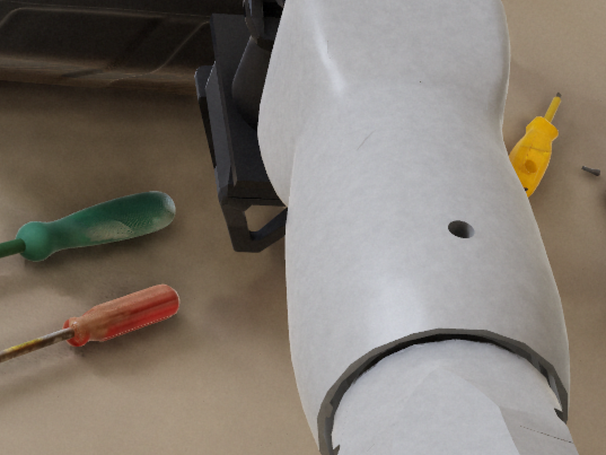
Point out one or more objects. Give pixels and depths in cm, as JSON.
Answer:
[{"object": "green screwdriver", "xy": [151, 204], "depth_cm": 152.6}, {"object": "yellow screwdriver", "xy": [533, 158], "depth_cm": 176.3}, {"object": "red screwdriver", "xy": [113, 324], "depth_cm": 146.3}]

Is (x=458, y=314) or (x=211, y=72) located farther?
(x=211, y=72)

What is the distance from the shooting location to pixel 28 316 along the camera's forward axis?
145.4 cm

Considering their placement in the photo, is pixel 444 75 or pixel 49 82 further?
pixel 49 82

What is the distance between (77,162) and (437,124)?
0.43 meters

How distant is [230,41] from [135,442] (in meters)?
0.20

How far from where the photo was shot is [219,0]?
150.7 centimetres

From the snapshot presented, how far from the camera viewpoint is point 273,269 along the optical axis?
5.209 feet

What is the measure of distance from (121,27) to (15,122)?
8.0cm

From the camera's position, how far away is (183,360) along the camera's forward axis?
1.50 m

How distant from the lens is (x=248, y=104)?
55.20 inches

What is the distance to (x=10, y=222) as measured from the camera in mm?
1486

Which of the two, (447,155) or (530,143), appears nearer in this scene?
(447,155)

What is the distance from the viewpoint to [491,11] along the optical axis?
4.029 feet

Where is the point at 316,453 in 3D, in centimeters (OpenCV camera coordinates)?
(0.7, 11.7, 152.0)

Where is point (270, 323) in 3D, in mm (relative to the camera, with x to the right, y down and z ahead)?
(-17, 51, 1560)

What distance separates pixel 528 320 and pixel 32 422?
0.40m

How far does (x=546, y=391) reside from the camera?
1.05 m
